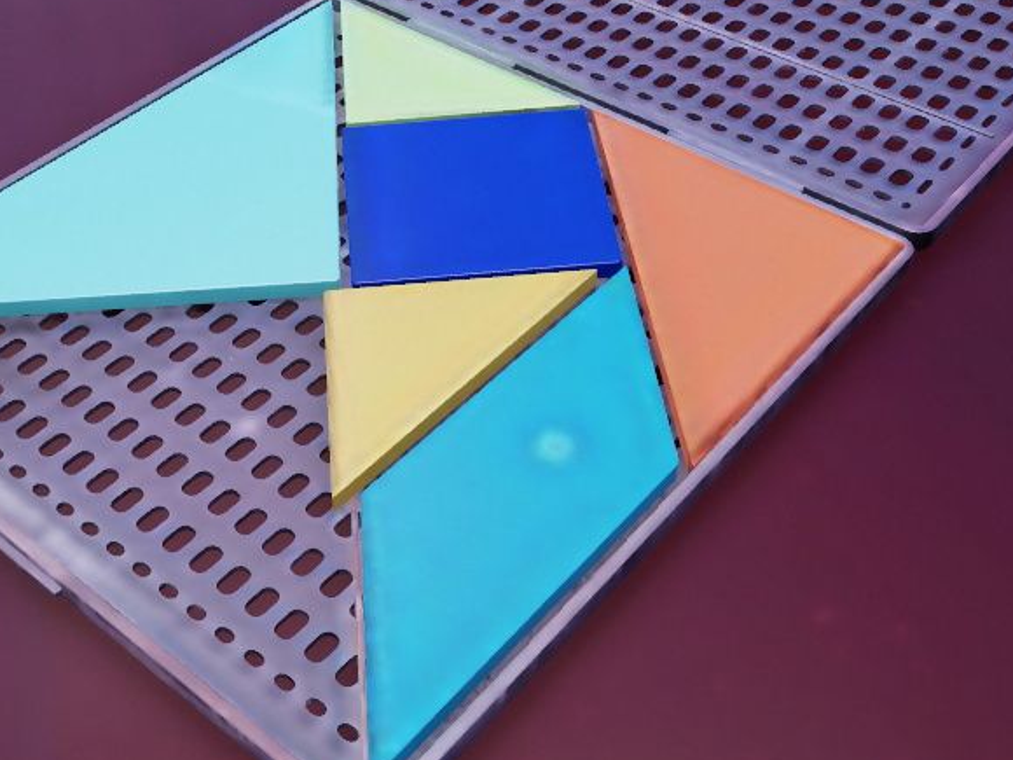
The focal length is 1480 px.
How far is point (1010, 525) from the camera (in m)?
0.221
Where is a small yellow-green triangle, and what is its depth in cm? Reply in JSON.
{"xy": [444, 84], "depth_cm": 30.8}
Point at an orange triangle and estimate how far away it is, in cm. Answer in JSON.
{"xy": [697, 269], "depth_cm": 26.0}
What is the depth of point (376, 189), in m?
0.282
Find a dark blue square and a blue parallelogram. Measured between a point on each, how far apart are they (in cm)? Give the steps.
Dark blue square: at (446, 226), depth ≈ 27.2 cm
Blue parallelogram: at (524, 455), depth ≈ 22.9 cm
Gap across the image ≈ 3.8 cm
Depth gap = 27.2 - 22.9 = 4.3 cm
Total distance = √(gap across the image² + depth gap²) = √(3.8² + 4.3²) = 5.7 cm
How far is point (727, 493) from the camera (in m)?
0.228
